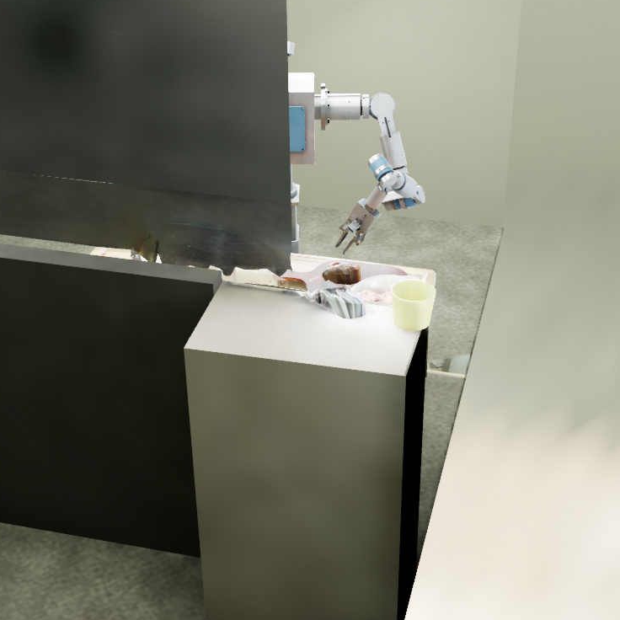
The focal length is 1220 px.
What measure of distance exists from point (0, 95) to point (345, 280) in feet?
4.292

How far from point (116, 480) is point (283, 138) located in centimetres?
144.6

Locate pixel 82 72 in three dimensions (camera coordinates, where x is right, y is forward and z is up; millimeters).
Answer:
(-681, 3640, 709)

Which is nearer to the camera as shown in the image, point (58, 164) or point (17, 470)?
point (58, 164)

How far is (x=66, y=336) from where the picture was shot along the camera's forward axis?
3.999 m

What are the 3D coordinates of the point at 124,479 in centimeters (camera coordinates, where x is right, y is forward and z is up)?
(-65.4, 428.0, -59.7)

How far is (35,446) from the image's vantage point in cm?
430.2

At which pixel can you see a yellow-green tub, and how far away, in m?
(412, 297), 3.656 m

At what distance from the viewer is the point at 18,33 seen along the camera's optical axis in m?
3.624

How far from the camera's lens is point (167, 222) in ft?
12.606

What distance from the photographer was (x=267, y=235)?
3.772 metres

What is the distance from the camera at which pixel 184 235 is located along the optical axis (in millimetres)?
3846

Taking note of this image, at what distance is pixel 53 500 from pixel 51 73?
160.6 cm

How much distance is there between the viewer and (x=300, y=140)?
4327 millimetres

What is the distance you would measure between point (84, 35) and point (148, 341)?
0.982m

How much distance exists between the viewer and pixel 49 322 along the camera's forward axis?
3986 mm

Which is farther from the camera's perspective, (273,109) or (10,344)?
(10,344)
